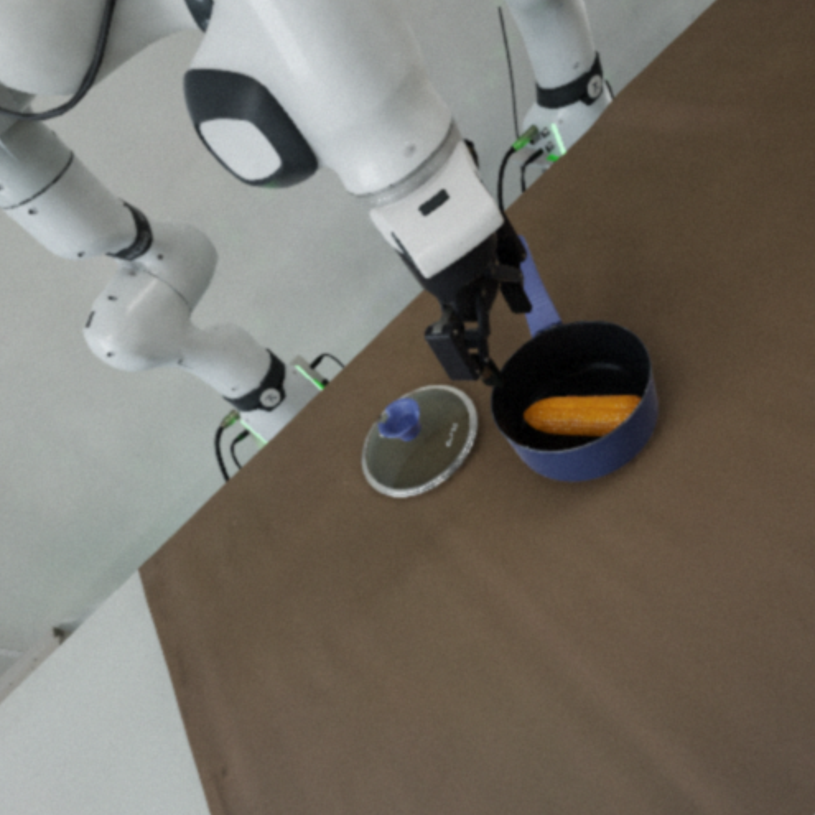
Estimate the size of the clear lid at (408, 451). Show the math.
Real size ≈ 17.2 cm
Endpoints: (373, 487), (465, 395)
Size in the image = √((465 - 373)² + (487 - 395)²) = 130 px
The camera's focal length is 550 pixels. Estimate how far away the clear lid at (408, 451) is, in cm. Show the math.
Depth = focal length × real size / size in the image = 550 × 17.2 / 130 = 72.8 cm
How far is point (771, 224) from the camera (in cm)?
66.0
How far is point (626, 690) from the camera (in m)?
0.478
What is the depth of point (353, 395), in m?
0.856
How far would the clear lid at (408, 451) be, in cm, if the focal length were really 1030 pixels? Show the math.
Depth = focal length × real size / size in the image = 1030 × 17.2 / 130 = 136.3 cm
